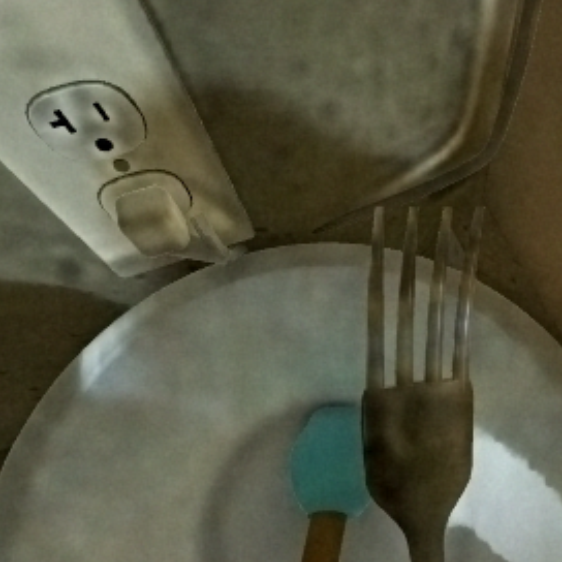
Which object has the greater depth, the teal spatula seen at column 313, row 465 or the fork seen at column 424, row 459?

The teal spatula.

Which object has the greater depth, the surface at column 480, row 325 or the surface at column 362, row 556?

The surface at column 362, row 556.

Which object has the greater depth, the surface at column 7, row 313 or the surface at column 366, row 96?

The surface at column 7, row 313.

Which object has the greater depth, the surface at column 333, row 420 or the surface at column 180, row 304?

The surface at column 333, row 420.

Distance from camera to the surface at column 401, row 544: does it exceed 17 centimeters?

Yes.

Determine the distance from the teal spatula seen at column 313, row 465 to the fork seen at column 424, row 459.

19.8 centimeters.

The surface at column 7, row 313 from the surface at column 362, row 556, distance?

24.2 centimeters.

